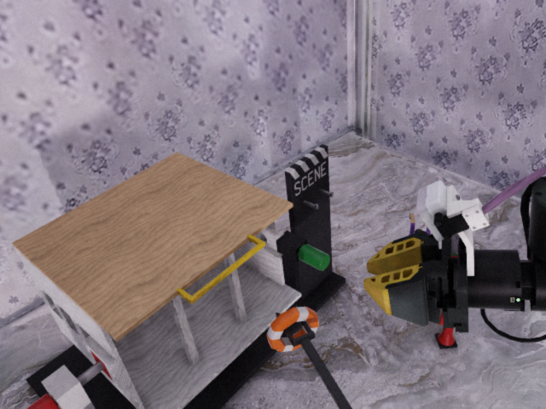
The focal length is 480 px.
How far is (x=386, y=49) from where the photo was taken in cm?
90.4

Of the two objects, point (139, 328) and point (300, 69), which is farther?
point (300, 69)

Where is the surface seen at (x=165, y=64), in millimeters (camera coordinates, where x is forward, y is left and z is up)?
(674, 153, 199)

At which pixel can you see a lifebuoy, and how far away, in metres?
(285,343), 0.405 metres

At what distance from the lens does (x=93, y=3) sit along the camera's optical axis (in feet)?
1.90

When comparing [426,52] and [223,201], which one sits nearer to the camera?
[223,201]

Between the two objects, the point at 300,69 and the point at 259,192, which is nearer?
the point at 259,192

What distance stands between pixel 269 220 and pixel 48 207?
36.3 centimetres

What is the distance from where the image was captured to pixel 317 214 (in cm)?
56.9

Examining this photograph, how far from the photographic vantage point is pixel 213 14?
69.6cm

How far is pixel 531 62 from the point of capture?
0.72m

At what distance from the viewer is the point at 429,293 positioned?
451 millimetres

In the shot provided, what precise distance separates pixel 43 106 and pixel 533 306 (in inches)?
22.89

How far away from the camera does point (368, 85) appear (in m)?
0.95

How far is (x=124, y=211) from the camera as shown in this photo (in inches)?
18.45

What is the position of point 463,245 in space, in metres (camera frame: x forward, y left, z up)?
(0.464, -0.187, -0.041)

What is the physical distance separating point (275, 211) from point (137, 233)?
128mm

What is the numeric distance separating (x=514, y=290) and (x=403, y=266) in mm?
108
